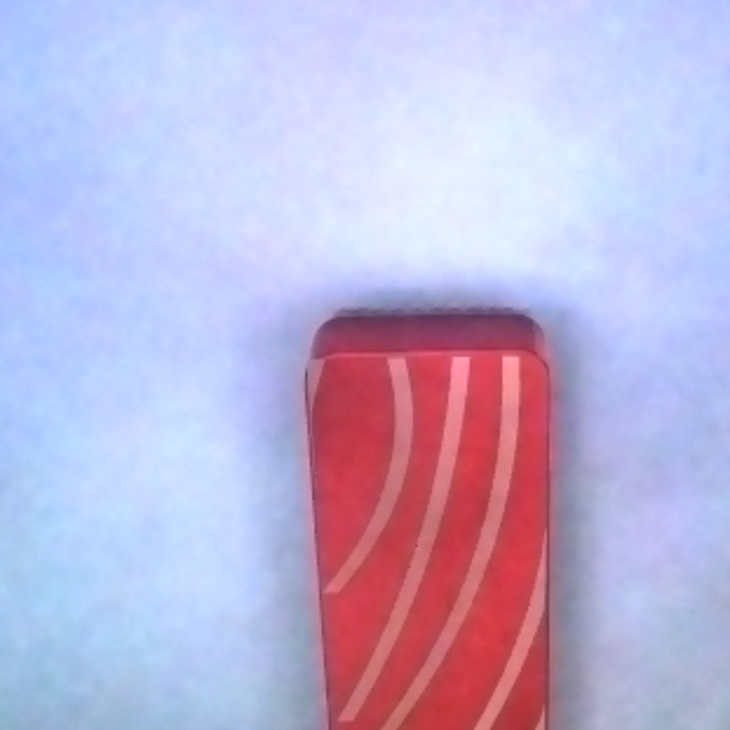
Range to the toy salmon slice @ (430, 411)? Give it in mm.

The toy salmon slice @ (430, 411) sits about 159 millimetres away.

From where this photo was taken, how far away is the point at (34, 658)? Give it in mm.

That's 190 millimetres.

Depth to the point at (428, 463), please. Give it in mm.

Its depth is about 162 millimetres.

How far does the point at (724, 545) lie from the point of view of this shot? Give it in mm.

Roughly 178 millimetres.

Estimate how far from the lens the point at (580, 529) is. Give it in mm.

About 178 millimetres.

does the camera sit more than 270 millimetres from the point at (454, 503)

no

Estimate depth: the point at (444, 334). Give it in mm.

Estimated at 160 millimetres.

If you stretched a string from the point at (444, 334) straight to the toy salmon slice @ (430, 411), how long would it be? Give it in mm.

It comes to 9 millimetres.

